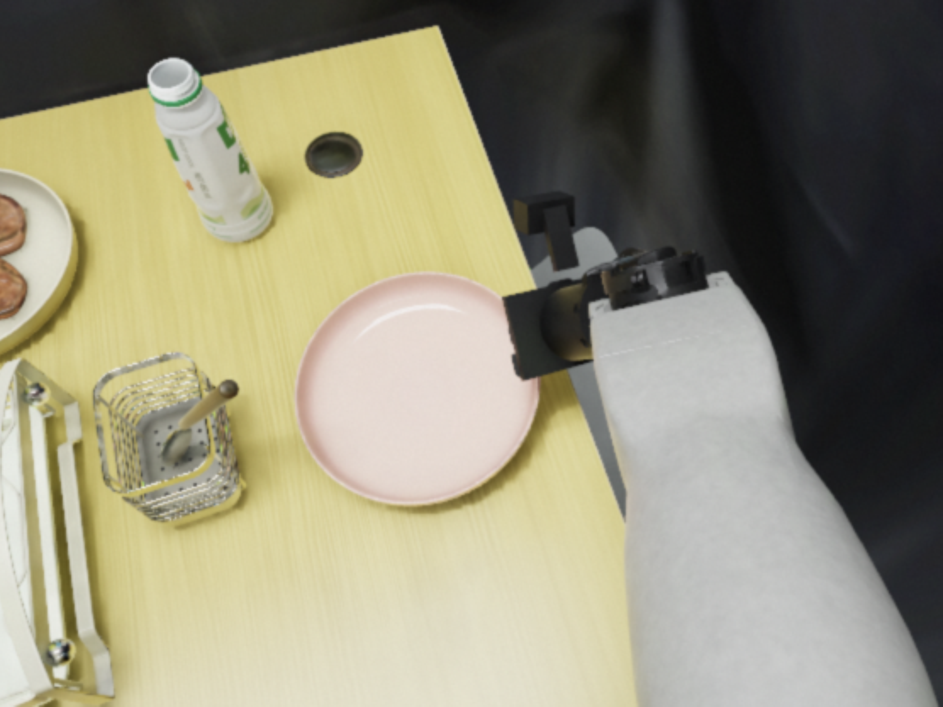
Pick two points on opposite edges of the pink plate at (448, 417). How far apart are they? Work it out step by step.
Actual size ≈ 20.6 cm
Edge pixels: (363, 288), (464, 494)
Size in the image = √((464 - 363)² + (494 - 288)²) = 229 px
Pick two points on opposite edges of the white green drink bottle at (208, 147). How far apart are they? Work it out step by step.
Actual size ≈ 5.9 cm
Edge pixels: (174, 165), (238, 133)
Size in the image = √((238 - 174)² + (165 - 133)²) = 72 px
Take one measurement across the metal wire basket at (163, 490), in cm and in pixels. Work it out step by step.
Actual size ≈ 13.5 cm
Edge pixels: (148, 359), (183, 523)
Size in the image = √((183 - 148)² + (523 - 359)²) = 168 px
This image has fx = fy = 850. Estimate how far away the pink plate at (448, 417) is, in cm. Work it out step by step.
Distance from the camera = focal length · actual size / size in the image = 850 · 20.6 / 229 = 76.5 cm
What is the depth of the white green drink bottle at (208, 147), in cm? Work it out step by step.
Distance from the camera = focal length · actual size / size in the image = 850 · 5.9 / 72 = 69.7 cm
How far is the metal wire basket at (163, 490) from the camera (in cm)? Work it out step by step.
Distance from the camera = focal length · actual size / size in the image = 850 · 13.5 / 168 = 68.3 cm
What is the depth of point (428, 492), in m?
0.697
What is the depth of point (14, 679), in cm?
62.4
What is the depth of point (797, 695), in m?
0.267
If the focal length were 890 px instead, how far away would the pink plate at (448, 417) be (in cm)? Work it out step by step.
Distance from the camera = focal length · actual size / size in the image = 890 · 20.6 / 229 = 80.1 cm
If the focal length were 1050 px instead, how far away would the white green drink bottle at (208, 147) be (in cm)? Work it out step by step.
Distance from the camera = focal length · actual size / size in the image = 1050 · 5.9 / 72 = 86.0 cm
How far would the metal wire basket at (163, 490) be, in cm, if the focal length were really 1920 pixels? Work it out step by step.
Distance from the camera = focal length · actual size / size in the image = 1920 · 13.5 / 168 = 154.3 cm
